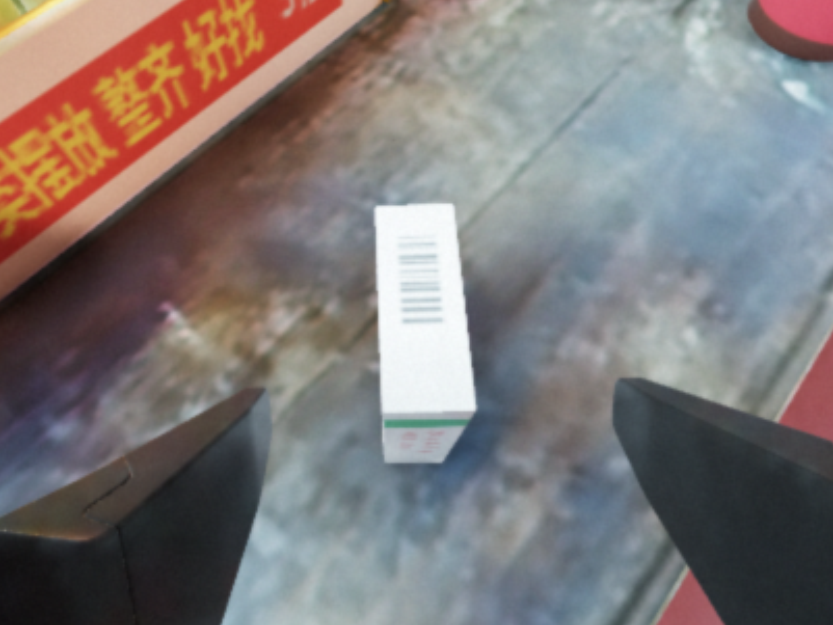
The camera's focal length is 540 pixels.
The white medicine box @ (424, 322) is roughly 0.019 m across.
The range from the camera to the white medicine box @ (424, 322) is 0.122 m.
